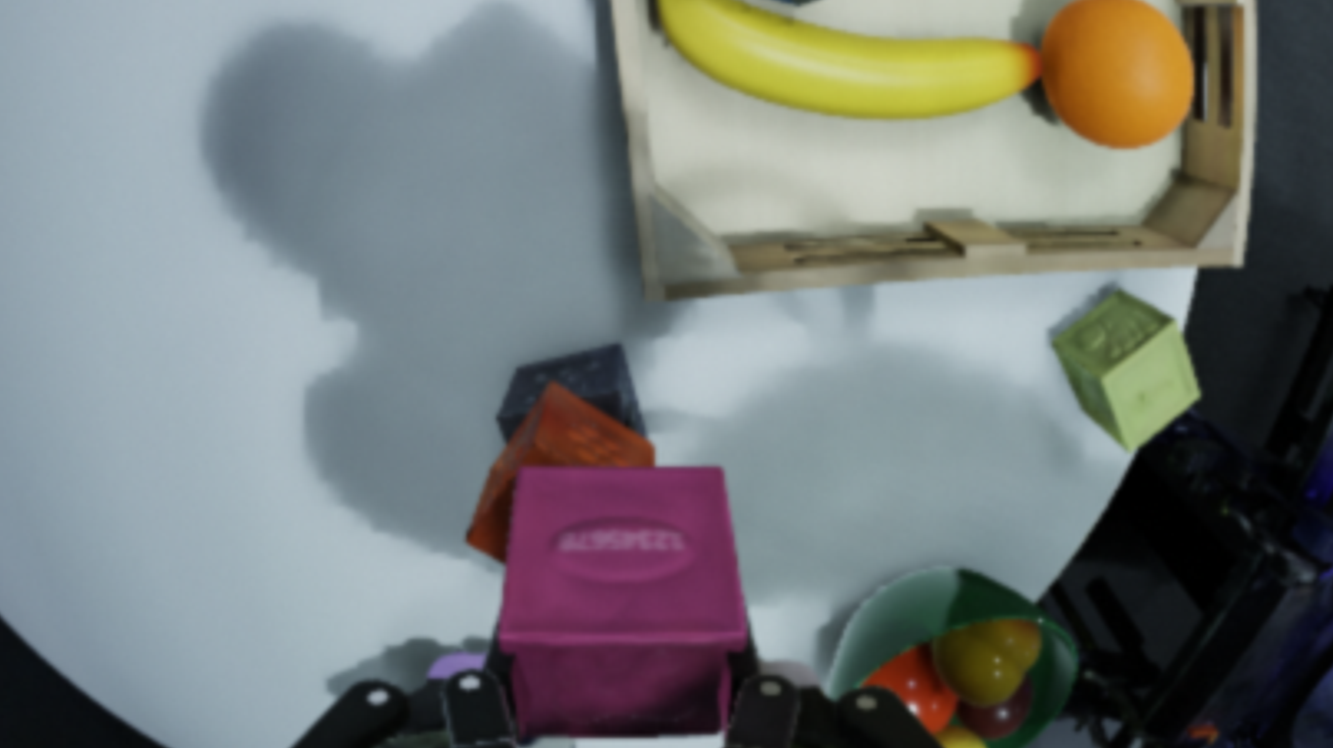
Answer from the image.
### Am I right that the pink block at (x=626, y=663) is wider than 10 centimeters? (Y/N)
N.

